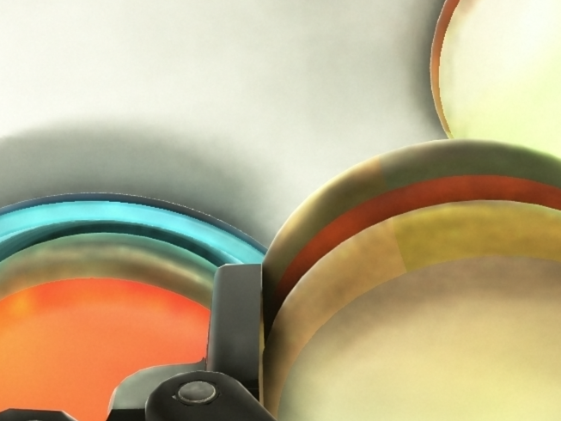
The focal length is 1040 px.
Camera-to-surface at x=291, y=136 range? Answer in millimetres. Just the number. 218
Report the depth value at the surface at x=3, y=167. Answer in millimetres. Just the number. 221
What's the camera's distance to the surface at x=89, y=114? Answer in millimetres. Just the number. 215
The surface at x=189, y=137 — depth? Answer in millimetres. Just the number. 218
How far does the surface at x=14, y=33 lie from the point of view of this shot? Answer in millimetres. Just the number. 205
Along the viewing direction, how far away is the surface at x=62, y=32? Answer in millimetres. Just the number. 205
